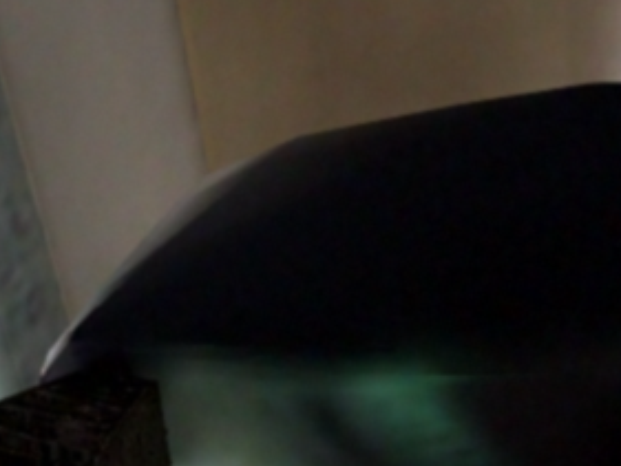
From the camera, how far is pixel (x=504, y=398)?
A: 7 inches B: 4 inches
Answer: A
Give the depth of pixel (x=337, y=297) relative to the camera.
A: 4 inches B: 7 inches
Answer: B
quick q: pixel (x=142, y=316) under 3.5 inches from the cam?
A: Yes B: No
Answer: B
I need the actual distance from pixel (x=423, y=394) to pixel (x=138, y=321), not the on-screen one.
Answer: 2 inches.
How far off is pixel (x=491, y=195) from whoever took this picture?
A: 7 inches B: 12 inches
Answer: A
At what distance from the camera does pixel (x=438, y=191) appear?
A: 4 inches B: 7 inches
Answer: B
Checking: how far is pixel (x=423, y=394) from my camera right now?
A: 7 inches B: 4 inches
Answer: A
Estimate how far pixel (x=438, y=191) lies from pixel (x=337, y=297) in the physical scene.
Answer: 1 inch.
